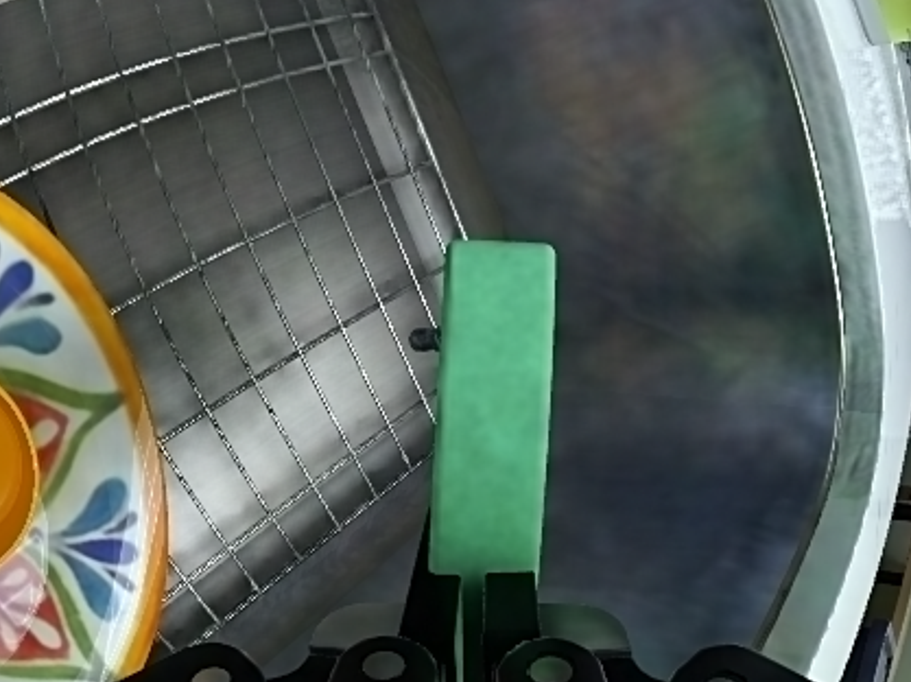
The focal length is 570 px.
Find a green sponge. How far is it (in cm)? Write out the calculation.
Position in the image: (492, 440)
Endpoints: (433, 487), (543, 493)
Size in pixels = sqrt((543 - 433)^2 + (493 - 487)^2) = 110 px
Real size: about 1.5 cm
Distance = focal length * real size / size in pixels = 570 * 1.5 / 110 = 7.8 cm
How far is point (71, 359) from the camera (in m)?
0.174
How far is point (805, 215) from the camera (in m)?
0.224
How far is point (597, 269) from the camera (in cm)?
31.1
